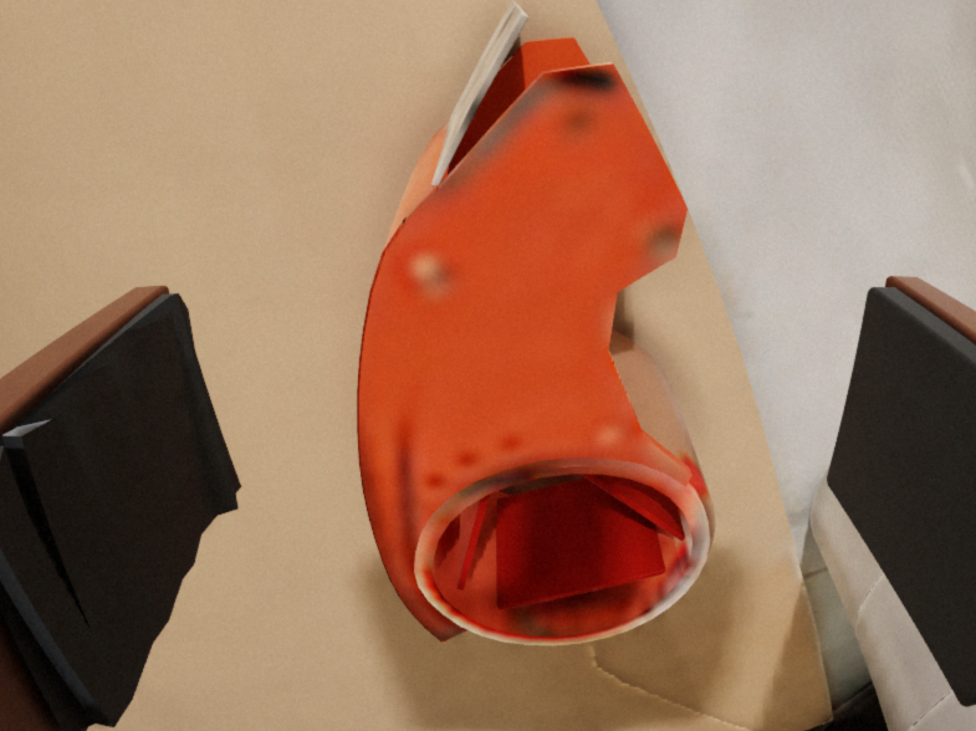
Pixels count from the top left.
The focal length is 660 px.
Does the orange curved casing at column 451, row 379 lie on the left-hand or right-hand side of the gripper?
left

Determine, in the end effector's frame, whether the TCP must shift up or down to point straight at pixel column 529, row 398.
down

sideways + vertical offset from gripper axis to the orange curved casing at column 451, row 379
left: 0.014 metres / down: 0.025 metres

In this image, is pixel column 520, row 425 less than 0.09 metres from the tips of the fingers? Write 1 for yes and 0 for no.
1

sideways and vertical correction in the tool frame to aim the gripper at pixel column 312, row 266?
left: 0.057 metres / down: 0.018 metres

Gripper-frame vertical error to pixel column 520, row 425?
down: 0.037 metres

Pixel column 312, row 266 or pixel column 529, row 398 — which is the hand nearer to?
pixel column 529, row 398

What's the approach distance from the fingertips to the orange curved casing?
0.054 metres

